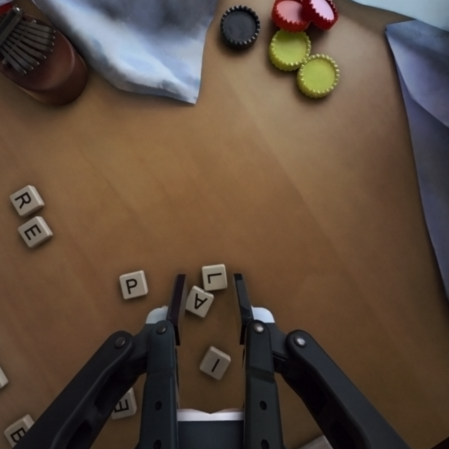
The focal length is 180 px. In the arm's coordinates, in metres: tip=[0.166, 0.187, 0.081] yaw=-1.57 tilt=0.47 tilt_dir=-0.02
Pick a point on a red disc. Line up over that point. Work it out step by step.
Red disc: pixel (321, 9)
Going straight down, the gripper lands at: (209, 279)
Error right in the picture ≈ 0.087 m
Error up in the picture ≈ 0.211 m
Picture right, in the arm's axes = (cos(yaw), sin(yaw)) = (cos(-1.57), sin(-1.57)) = (0.001, -1.000)
Picture up, in the arm's axes = (-sin(yaw), cos(yaw)) = (1.000, 0.001)
Move = error right * picture right + error up * picture up = 0.087 * (0.001, -1.000) + 0.211 * (1.000, 0.001) = (0.211, -0.087) m
Target = tip + move = (0.166, 0.187) + (0.211, -0.087) = (0.377, 0.100) m
Length of the move = sqrt(0.211^2 + (-0.087)^2) = 0.228 m
Lined up before moving (within 0.02 m)? 0.228 >= 0.02, so no
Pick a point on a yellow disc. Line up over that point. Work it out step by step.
Yellow disc: pixel (291, 51)
Going straight down, the gripper lands at: (209, 279)
Error right in the picture ≈ 0.066 m
Error up in the picture ≈ 0.184 m
Picture right, in the arm's axes = (cos(yaw), sin(yaw)) = (cos(-1.57), sin(-1.57)) = (0.001, -1.000)
Picture up, in the arm's axes = (-sin(yaw), cos(yaw)) = (1.000, 0.001)
Move = error right * picture right + error up * picture up = 0.066 * (0.001, -1.000) + 0.184 * (1.000, 0.001) = (0.184, -0.066) m
Target = tip + move = (0.166, 0.187) + (0.184, -0.066) = (0.350, 0.121) m
Length of the move = sqrt(0.184^2 + (-0.066)^2) = 0.195 m
Lined up before moving (within 0.02 m)? 0.195 >= 0.02, so no
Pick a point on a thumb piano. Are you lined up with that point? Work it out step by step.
Thumb piano: pixel (59, 77)
Going straight down, the gripper lands at: (209, 279)
Error right in the picture ≈ -0.110 m
Error up in the picture ≈ 0.151 m
Picture right, in the arm's axes = (cos(yaw), sin(yaw)) = (cos(-1.57), sin(-1.57)) = (0.001, -1.000)
Picture up, in the arm's axes = (-sin(yaw), cos(yaw)) = (1.000, 0.001)
Move = error right * picture right + error up * picture up = -0.110 * (0.001, -1.000) + 0.151 * (1.000, 0.001) = (0.151, 0.110) m
Target = tip + move = (0.166, 0.187) + (0.151, 0.110) = (0.317, 0.297) m
Length of the move = sqrt(0.151^2 + 0.110^2) = 0.187 m
Lined up (within 0.02 m)? 0.187 >= 0.02, so no
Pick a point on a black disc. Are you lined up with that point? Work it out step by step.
Black disc: pixel (242, 37)
Going straight down, the gripper lands at: (209, 279)
Error right in the picture ≈ 0.026 m
Error up in the picture ≈ 0.195 m
Picture right, in the arm's axes = (cos(yaw), sin(yaw)) = (cos(-1.57), sin(-1.57)) = (0.001, -1.000)
Picture up, in the arm's axes = (-sin(yaw), cos(yaw)) = (1.000, 0.001)
Move = error right * picture right + error up * picture up = 0.026 * (0.001, -1.000) + 0.195 * (1.000, 0.001) = (0.195, -0.026) m
Target = tip + move = (0.166, 0.187) + (0.195, -0.026) = (0.361, 0.161) m
Length of the move = sqrt(0.195^2 + (-0.026)^2) = 0.197 m
Lined up (within 0.02 m)? 0.197 >= 0.02, so no
